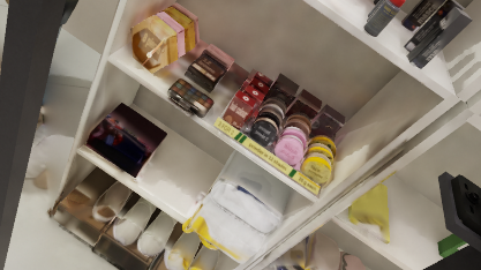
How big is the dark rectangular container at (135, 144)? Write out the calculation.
Physical size: about 17.6 cm
Edge pixels: (100, 121), (153, 156)
Apparent size = sqrt((153 - 100)^2 + (156 - 121)^2) = 64 px
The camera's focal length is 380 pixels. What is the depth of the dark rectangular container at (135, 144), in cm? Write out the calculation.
Depth = focal length * physical size / apparent size = 380 * 17.6 / 64 = 104.5 cm
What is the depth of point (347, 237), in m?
1.239
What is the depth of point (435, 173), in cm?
104.3
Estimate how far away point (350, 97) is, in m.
1.035
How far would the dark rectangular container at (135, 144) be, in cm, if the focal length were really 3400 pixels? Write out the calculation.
Depth = focal length * physical size / apparent size = 3400 * 17.6 / 64 = 935.0 cm
